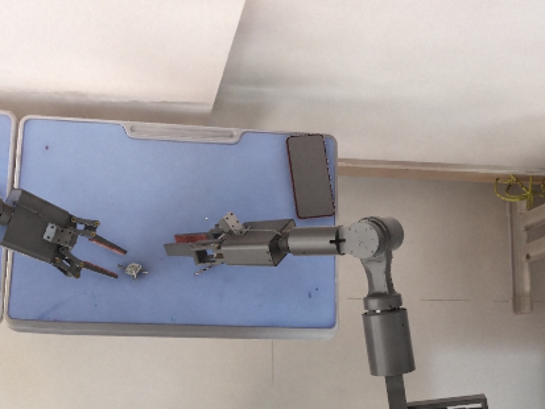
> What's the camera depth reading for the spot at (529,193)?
Approximately 7.6 ft.
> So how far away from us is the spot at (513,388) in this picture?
Approximately 7.5 ft.
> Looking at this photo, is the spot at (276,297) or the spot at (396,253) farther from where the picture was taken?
The spot at (396,253).
